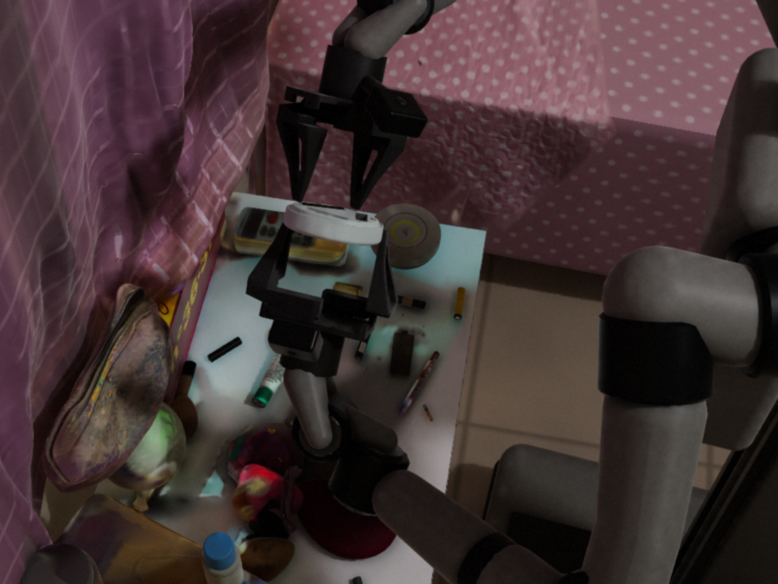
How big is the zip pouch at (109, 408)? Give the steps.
True size ~ 21.8 cm
Endpoints: (69, 493), (161, 302)
Size in pixels = sqrt((161 - 69)**2 + (493 - 302)**2) = 212 px
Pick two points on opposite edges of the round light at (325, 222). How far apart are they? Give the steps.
True size ~ 9.0 cm
Endpoints: (284, 216), (382, 232)
Size in pixels = sqrt((382 - 284)**2 + (232 - 216)**2) = 99 px
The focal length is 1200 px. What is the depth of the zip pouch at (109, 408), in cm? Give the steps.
Distance = focal length * true size / size in pixels = 1200 * 21.8 / 212 = 123.4 cm
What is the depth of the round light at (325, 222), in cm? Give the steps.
Distance = focal length * true size / size in pixels = 1200 * 9.0 / 99 = 109.1 cm
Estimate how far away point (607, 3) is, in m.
2.074
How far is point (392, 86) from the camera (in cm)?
193.8
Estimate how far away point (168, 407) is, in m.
1.298
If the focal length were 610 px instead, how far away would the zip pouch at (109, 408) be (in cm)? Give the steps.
Distance = focal length * true size / size in pixels = 610 * 21.8 / 212 = 62.7 cm
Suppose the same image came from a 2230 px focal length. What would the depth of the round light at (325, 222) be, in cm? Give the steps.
Distance = focal length * true size / size in pixels = 2230 * 9.0 / 99 = 202.7 cm
